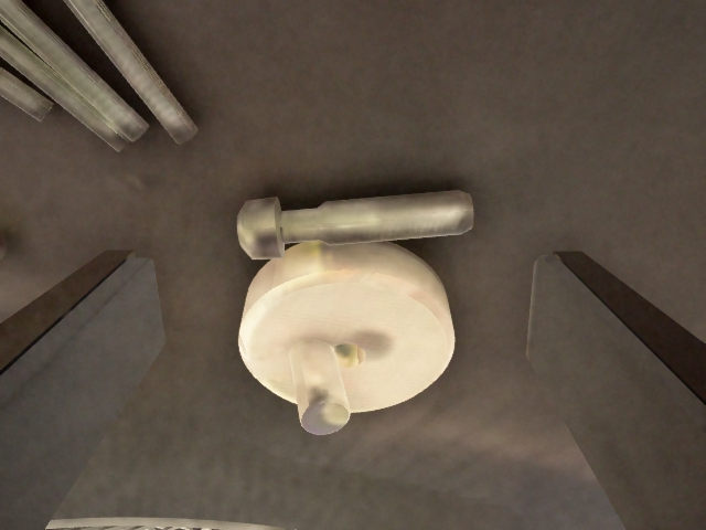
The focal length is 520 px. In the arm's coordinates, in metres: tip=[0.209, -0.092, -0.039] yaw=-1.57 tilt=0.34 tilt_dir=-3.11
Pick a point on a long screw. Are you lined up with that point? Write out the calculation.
Long screw: at (110, 105)
Where the gripper would land: (344, 242)
Gap right in the image ≈ -0.034 m
Gap up in the image ≈ 0.022 m
Image right, in the arm's axes = (cos(yaw), sin(yaw)) = (cos(-1.57), sin(-1.57)) = (0.001, -1.000)
Image up, in the arm's axes = (-sin(yaw), cos(yaw)) = (1.000, 0.001)
Move = gap right * image right + gap up * image up = -0.034 * (0.001, -1.000) + 0.022 * (1.000, 0.001) = (0.022, 0.034) m
New position = tip + move = (0.209, -0.092) + (0.022, 0.034) = (0.231, -0.058) m
Length of the move = sqrt(0.022^2 + 0.034^2) = 0.040 m
Lined up (within 0.02 m)? 0.040 >= 0.02, so no
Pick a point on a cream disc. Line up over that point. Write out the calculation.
Cream disc: at (330, 348)
Where the gripper would land: (344, 242)
Gap right in the image ≈ -0.003 m
Gap up in the image ≈ -0.020 m
Image right, in the arm's axes = (cos(yaw), sin(yaw)) = (cos(-1.57), sin(-1.57)) = (0.001, -1.000)
Image up, in the arm's axes = (-sin(yaw), cos(yaw)) = (1.000, 0.001)
Move = gap right * image right + gap up * image up = -0.003 * (0.001, -1.000) + (-0.020) * (1.000, 0.001) = (-0.020, 0.003) m
New position = tip + move = (0.209, -0.092) + (-0.020, 0.003) = (0.189, -0.089) m
Length of the move = sqrt((-0.020)^2 + 0.003^2) = 0.02022 m
Already lined up (within 0.02 m)? 0.02022 >= 0.02, so no
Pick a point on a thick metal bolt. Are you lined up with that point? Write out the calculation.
Thick metal bolt: at (268, 237)
Where the gripper would land: (344, 242)
Gap right in the image ≈ -0.012 m
Gap up in the image ≈ 0.003 m
Image right, in the arm's axes = (cos(yaw), sin(yaw)) = (cos(-1.57), sin(-1.57)) = (0.001, -1.000)
Image up, in the arm's axes = (-sin(yaw), cos(yaw)) = (1.000, 0.001)
Move = gap right * image right + gap up * image up = -0.012 * (0.001, -1.000) + 0.003 * (1.000, 0.001) = (0.003, 0.012) m
New position = tip + move = (0.209, -0.092) + (0.003, 0.012) = (0.212, -0.080) m
Length of the move = sqrt(0.003^2 + 0.012^2) = 0.012 m
Lined up (within 0.02 m)? 0.012 < 0.02, so yes
